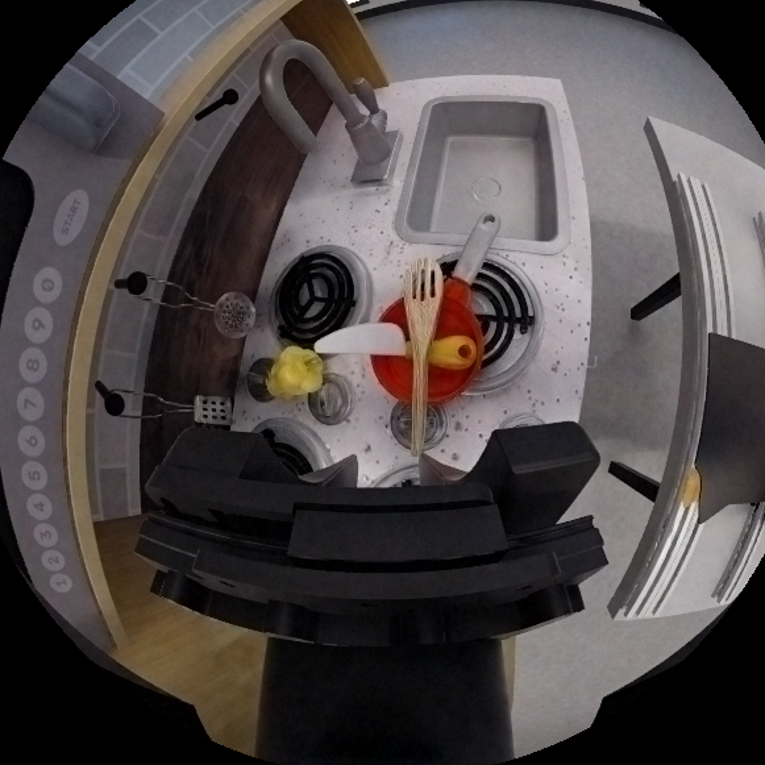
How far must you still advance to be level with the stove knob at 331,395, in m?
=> about 0.119 metres
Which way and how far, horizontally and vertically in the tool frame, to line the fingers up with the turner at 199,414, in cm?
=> 18.1 centimetres left, 4.5 centimetres down
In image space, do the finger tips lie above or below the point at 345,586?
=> above
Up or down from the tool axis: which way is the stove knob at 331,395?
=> down
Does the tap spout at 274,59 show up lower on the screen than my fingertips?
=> no
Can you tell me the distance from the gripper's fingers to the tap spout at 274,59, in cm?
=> about 29.2 centimetres
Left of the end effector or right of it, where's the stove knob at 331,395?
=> left
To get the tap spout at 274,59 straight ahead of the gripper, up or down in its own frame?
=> up
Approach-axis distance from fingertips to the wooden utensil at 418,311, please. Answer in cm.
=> about 10.7 centimetres
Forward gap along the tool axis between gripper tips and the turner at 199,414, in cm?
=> about 7.3 centimetres
